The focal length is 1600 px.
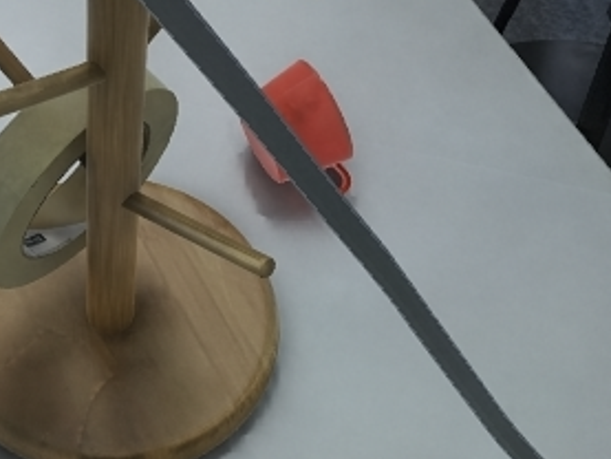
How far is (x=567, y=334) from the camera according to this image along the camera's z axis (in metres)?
0.824

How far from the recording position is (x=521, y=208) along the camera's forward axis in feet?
2.830

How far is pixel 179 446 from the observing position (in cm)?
75.1

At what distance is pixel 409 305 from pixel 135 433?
18.27 inches

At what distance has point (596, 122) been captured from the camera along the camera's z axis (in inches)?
56.89

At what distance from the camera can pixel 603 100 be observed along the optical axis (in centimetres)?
141.7

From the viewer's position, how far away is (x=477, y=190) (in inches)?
34.06

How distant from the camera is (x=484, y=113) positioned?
894 mm

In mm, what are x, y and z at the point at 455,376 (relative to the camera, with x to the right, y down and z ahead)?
(31, 30, 330)

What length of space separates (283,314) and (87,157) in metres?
0.180

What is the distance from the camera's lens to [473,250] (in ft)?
2.771

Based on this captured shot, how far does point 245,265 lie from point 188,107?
25.2 centimetres

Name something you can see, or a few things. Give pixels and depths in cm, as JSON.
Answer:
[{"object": "wooden mug tree", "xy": [162, 281], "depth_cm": 79.6}]

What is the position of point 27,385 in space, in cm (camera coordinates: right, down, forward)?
(-13.2, 7.4, 75.8)

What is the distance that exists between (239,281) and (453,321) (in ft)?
0.370
